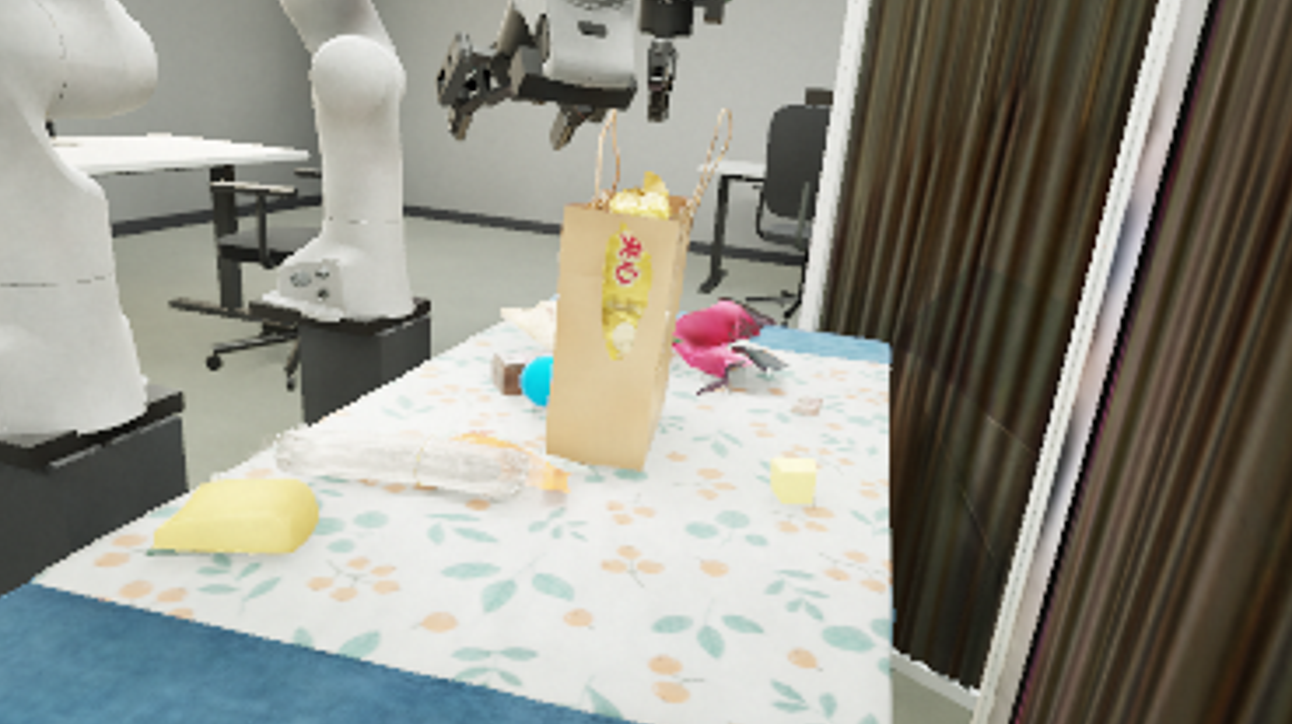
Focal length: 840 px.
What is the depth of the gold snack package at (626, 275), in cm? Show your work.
True span ≈ 12.5 cm
Edges: (626, 223), (626, 353)
Apparent span = 353 − 223 = 130 px
Depth = focal length × true span ÷ apparent span = 840 × 12.5 ÷ 130 = 80.8 cm
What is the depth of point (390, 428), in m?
0.895
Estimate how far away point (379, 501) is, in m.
0.739
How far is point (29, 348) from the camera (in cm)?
75.1
